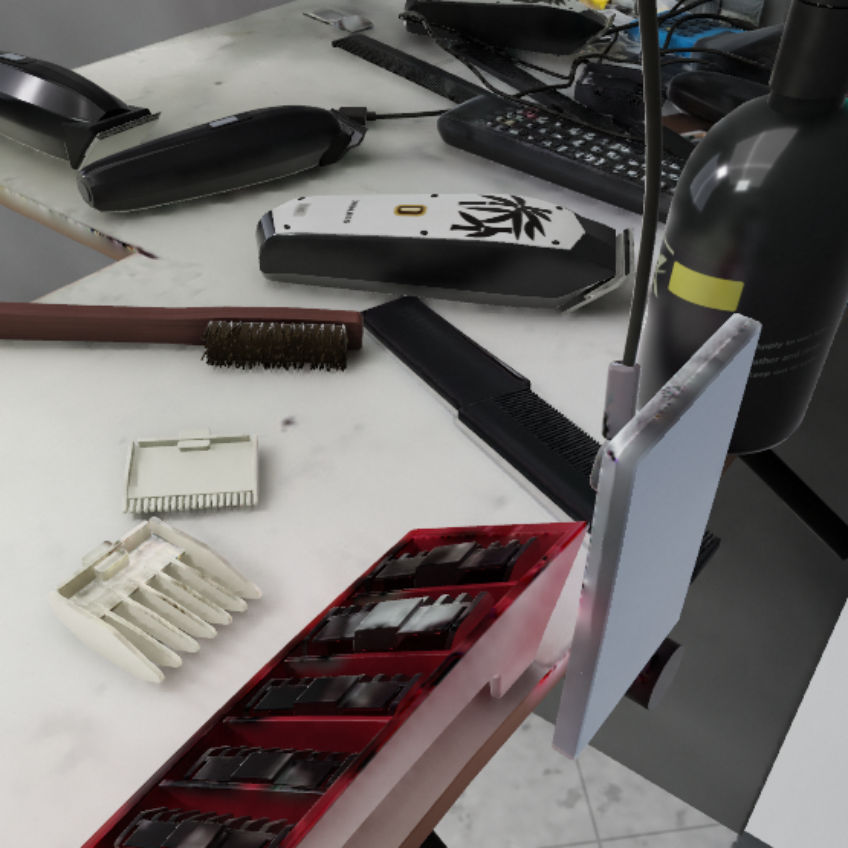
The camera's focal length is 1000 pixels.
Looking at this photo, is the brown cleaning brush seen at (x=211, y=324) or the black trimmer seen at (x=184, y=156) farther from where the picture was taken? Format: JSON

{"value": "black trimmer"}

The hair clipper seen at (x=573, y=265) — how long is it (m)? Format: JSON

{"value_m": 0.18}

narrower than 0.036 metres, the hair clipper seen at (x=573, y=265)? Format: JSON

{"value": false}

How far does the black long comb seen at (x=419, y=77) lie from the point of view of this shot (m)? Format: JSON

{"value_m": 0.70}

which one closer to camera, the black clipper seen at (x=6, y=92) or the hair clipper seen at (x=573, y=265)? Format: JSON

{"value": "hair clipper"}

